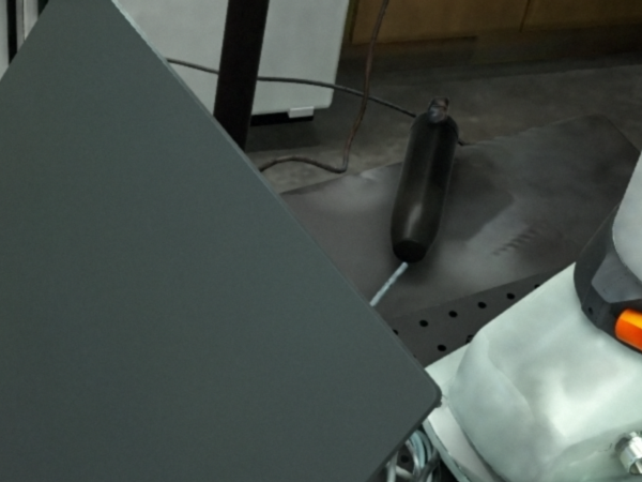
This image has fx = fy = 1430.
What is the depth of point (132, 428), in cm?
70.1
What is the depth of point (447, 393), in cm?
95.5
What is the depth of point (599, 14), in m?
2.633
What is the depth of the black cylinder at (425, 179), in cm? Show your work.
Physical span ≈ 3.8 cm
Endpoints: (400, 174), (448, 184)
Span in the image = √((448 − 400)² + (184 − 174)²) = 49 px
Distance from the camera = focal length × physical span / span in the image = 1430 × 3.8 / 49 = 110.9 cm
